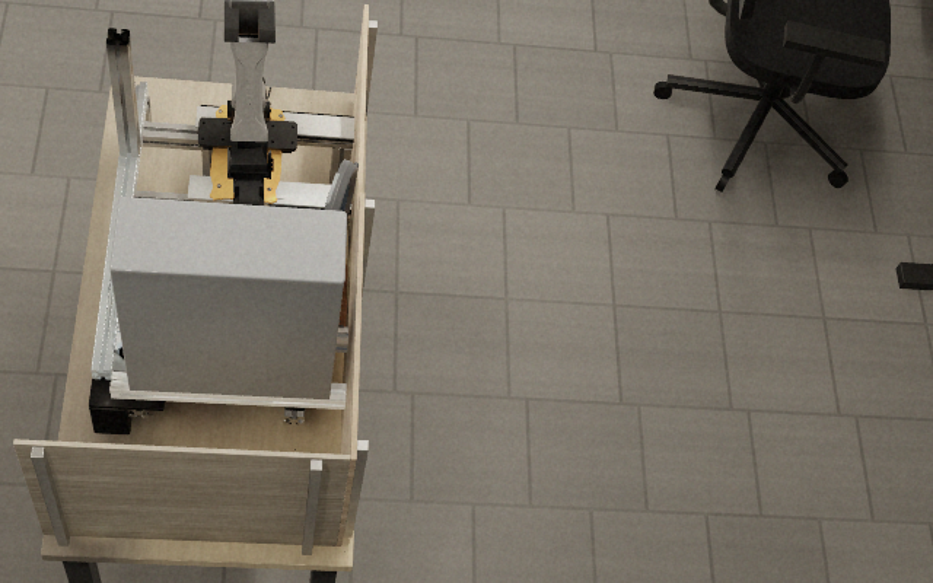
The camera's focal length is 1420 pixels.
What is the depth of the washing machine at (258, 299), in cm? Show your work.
Real span: about 37.4 cm
Endpoints: (113, 293), (340, 303)
Apparent span = sqrt((340 - 113)^2 + (303 - 293)^2) = 227 px
Depth = focal length * real span / apparent span = 1420 * 37.4 / 227 = 234.0 cm
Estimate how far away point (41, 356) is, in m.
3.651
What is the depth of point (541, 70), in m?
4.361
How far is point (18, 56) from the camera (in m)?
4.121
